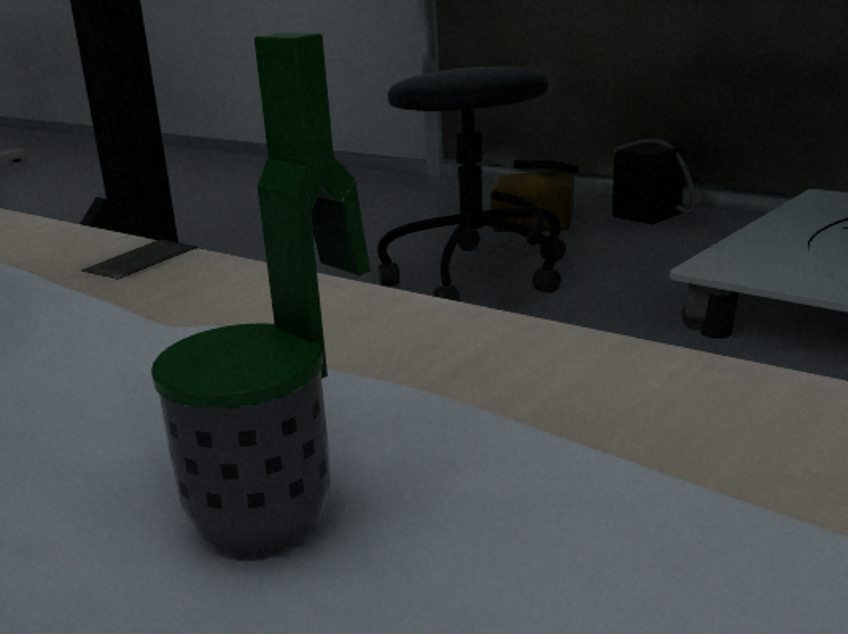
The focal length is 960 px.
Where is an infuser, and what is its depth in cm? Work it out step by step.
Pixel: (215, 394)
Opposite edges: (218, 547), (314, 33)
Apparent size = sqrt((314 - 218)**2 + (547 - 33)**2) = 523 px
Physical size ~ 7.4 cm
Depth = focal length * physical size / apparent size = 960 * 7.4 / 523 = 13.6 cm
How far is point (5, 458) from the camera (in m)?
0.178
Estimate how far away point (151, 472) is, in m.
0.168
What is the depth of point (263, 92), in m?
0.137
